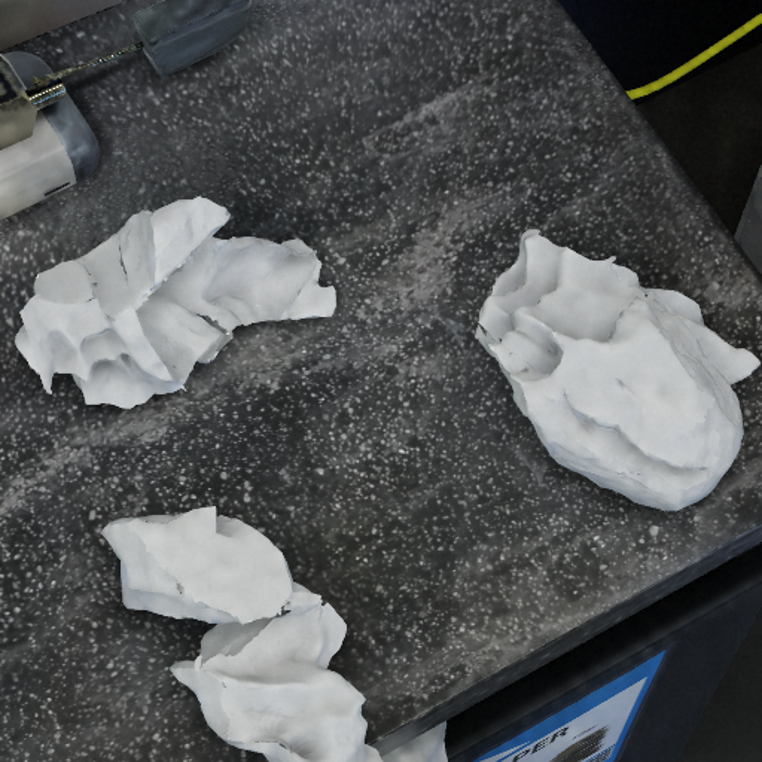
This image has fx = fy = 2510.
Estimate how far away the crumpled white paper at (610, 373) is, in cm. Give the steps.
True size ≈ 14.6 cm
Opposite edges: (483, 303), (739, 444)
Size in the image = sqrt((739 - 483)^2 + (444 - 303)^2) = 292 px
Distance = focal length * true size / size in the image = 2510 * 14.6 / 292 = 125.5 cm
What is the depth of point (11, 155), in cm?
132.4
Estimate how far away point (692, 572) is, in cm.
128.8
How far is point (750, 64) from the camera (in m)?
2.447
